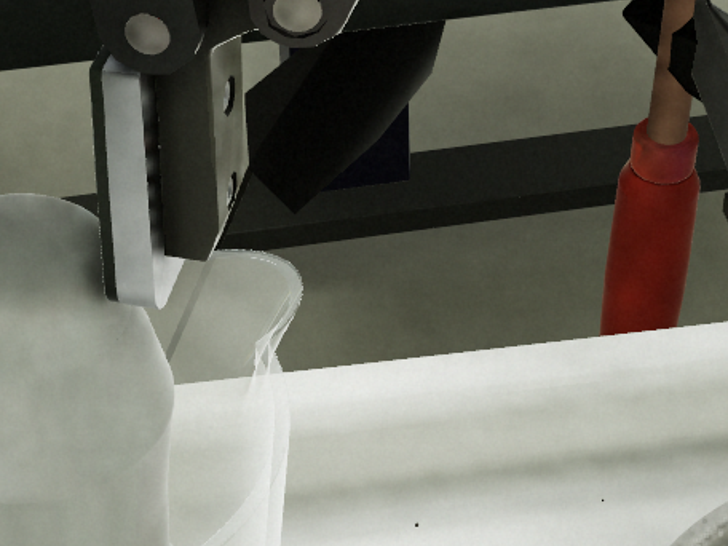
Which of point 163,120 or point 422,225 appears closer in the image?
point 163,120

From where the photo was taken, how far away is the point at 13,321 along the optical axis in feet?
0.942

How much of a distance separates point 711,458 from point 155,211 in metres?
0.184

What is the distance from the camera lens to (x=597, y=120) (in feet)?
6.054

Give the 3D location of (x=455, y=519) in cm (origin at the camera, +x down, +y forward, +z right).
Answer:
(4.5, 42.6, 1.7)

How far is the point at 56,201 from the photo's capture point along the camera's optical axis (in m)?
0.304

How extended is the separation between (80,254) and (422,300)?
1.368m

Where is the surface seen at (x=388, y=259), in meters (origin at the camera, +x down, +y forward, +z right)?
(-0.010, 1.698, 0.018)

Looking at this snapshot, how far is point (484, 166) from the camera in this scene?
5.501 feet

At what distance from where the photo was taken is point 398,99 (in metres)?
0.582

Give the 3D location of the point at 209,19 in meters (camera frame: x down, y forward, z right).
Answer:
(-0.029, 0.267, -0.018)

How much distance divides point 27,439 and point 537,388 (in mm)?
147

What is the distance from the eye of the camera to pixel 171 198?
11.20 inches

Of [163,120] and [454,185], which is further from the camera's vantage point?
[454,185]

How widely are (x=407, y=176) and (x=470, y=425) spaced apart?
4.043 ft

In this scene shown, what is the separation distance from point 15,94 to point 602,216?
0.485 m

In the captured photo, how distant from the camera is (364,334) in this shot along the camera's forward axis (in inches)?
64.11

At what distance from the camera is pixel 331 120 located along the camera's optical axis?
0.579 m

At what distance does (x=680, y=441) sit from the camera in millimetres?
437

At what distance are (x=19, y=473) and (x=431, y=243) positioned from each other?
142.3 cm
